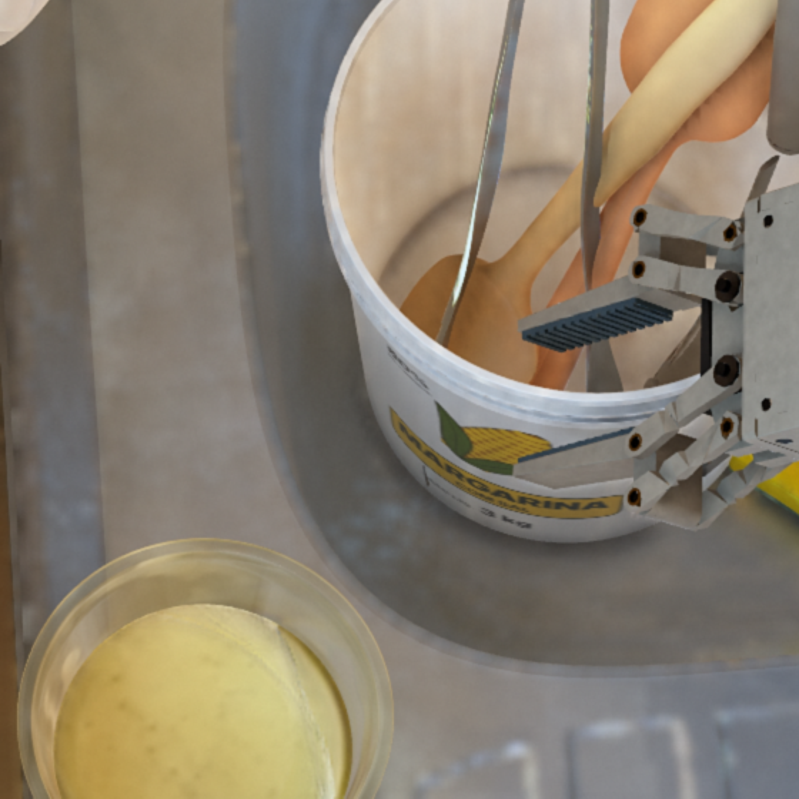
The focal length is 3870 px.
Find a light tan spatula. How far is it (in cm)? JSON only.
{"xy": [655, 94], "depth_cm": 136.8}
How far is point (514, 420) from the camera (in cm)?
134.4
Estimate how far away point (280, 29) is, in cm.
152.1
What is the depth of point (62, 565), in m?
1.34
